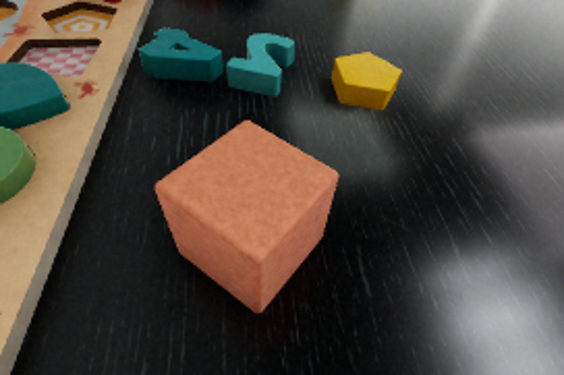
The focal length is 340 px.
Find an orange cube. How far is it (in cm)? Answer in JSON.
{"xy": [241, 235], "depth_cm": 7.7}
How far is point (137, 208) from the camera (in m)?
0.119
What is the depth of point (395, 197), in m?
0.135
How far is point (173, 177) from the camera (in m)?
0.085
